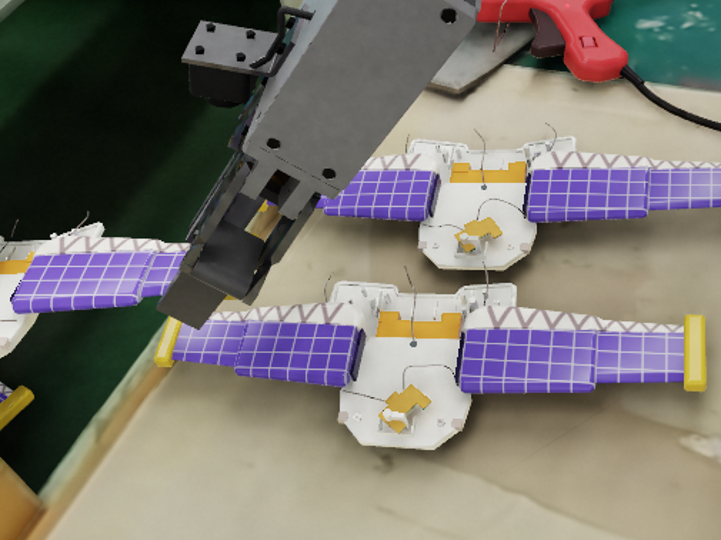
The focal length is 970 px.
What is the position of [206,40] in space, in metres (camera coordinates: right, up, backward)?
(-0.060, 0.089, -0.374)

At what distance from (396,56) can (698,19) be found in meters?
0.453

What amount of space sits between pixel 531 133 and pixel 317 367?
23.6 centimetres

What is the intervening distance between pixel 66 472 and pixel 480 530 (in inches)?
9.35

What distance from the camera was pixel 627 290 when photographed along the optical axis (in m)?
0.542

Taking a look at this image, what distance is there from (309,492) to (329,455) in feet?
0.076

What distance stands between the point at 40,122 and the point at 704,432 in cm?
58.7

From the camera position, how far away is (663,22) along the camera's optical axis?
27.43 inches

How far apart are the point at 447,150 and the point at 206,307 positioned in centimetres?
23.8

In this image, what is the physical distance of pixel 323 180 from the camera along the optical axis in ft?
1.165

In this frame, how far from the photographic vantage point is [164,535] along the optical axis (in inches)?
19.79

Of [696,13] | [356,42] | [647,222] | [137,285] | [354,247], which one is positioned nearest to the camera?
[356,42]

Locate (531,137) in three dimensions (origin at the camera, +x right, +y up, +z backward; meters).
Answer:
(0.113, 0.087, -0.644)

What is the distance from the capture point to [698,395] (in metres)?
0.489

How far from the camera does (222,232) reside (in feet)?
1.313

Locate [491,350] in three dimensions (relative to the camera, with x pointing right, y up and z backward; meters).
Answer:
(0.067, -0.041, -0.497)

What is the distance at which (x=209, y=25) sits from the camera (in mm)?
378

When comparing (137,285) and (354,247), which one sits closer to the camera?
(137,285)

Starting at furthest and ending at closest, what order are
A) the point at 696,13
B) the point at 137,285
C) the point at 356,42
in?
the point at 696,13
the point at 137,285
the point at 356,42

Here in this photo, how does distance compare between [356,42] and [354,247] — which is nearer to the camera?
[356,42]

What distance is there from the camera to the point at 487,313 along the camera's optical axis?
0.510 meters

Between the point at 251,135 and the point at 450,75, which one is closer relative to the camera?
the point at 251,135

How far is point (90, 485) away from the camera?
21.05 inches
